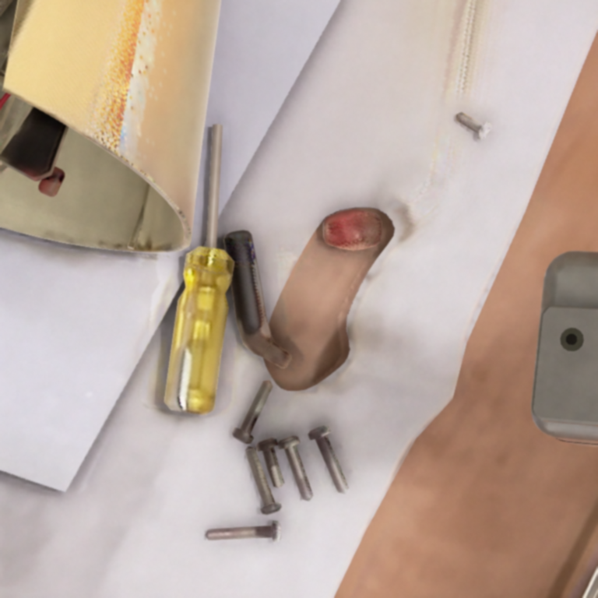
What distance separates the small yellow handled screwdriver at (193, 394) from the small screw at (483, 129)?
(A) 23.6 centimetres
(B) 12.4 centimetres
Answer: B
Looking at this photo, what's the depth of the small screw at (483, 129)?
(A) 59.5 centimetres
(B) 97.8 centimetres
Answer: A
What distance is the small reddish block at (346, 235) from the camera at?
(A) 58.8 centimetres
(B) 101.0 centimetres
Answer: A
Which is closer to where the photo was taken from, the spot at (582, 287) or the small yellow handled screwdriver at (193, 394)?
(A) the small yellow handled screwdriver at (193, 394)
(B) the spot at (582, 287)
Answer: B
